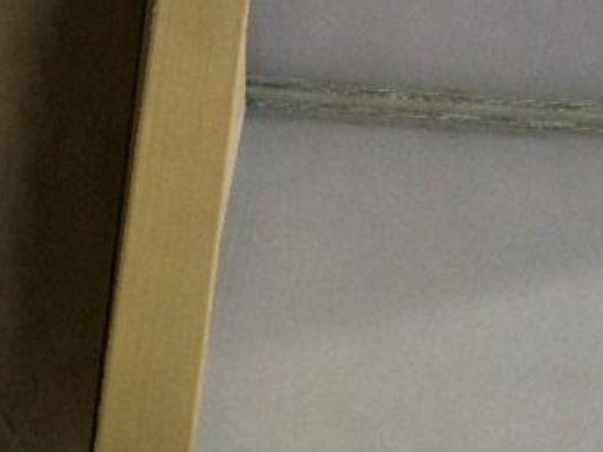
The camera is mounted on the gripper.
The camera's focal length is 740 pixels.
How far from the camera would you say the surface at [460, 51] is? It's about 92.6 cm away.
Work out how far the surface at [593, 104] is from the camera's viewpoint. I'd say 95.6 cm.
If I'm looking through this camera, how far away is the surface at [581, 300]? Around 82.5 cm.
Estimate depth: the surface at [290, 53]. The surface at [290, 53] sits about 93.9 cm away.
